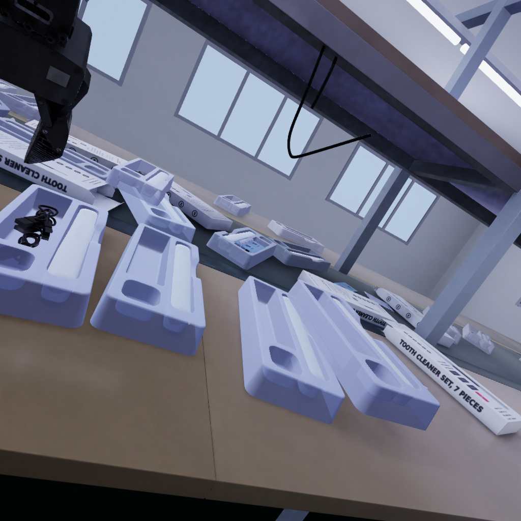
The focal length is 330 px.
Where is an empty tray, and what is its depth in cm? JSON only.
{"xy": [348, 344], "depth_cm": 36.3}
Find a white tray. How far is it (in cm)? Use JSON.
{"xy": [213, 243], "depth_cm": 66.7}
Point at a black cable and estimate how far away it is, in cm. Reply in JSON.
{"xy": [25, 222], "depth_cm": 35.2}
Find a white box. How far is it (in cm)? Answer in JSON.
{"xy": [493, 405], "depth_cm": 55.0}
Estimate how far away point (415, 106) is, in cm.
58.0
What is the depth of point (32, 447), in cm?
17.8
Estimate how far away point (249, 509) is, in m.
1.075
